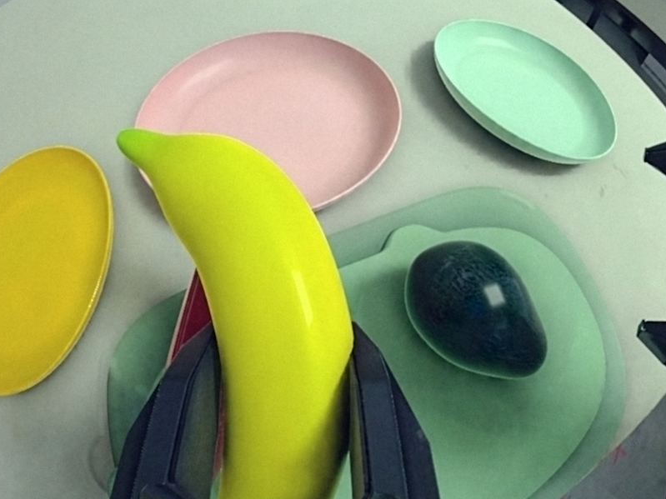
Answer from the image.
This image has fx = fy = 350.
depth to the mint green plate at (539,107)	27.1 cm
the mint green plate at (539,107) to the yellow banana at (295,282) dist	31.4 cm
proximity winner the dark green avocado at (461,303) vs the yellow plate at (13,271)	The dark green avocado
distance from camera to the yellow banana at (295,282)	7.6 cm
pixel (456,270)/pixel (169,201) farther from lens	Pixel (456,270)
